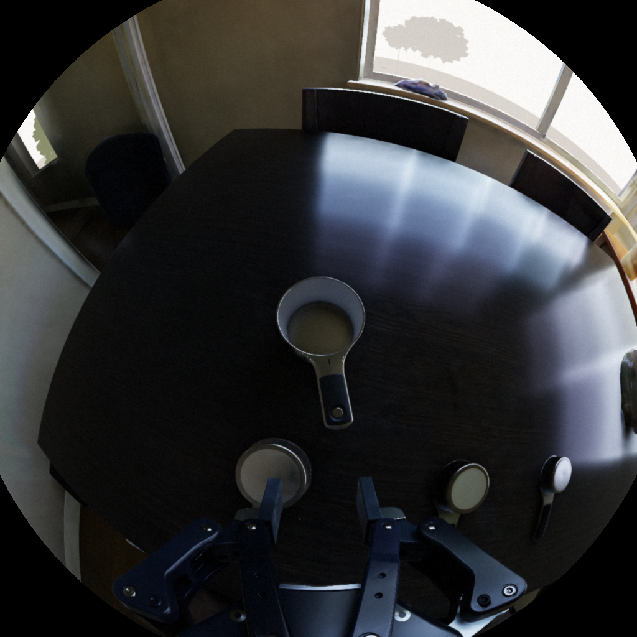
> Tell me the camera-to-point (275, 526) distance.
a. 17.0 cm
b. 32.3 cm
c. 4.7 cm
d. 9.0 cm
d.
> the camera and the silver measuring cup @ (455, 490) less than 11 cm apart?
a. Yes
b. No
b.
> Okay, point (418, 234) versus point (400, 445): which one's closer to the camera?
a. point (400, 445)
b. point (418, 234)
a.
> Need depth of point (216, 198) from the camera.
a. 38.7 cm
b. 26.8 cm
a.
